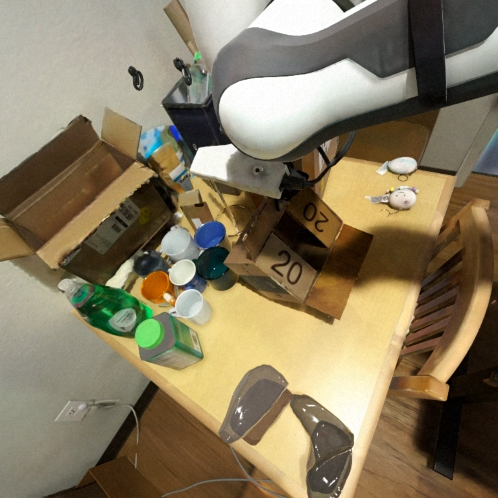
- would the white mug located at (x=196, y=310) be more than 20 centimeters across
(Y/N)
- N
- Need the white mug located at (x=196, y=310)'s length.
- 10.5 centimeters
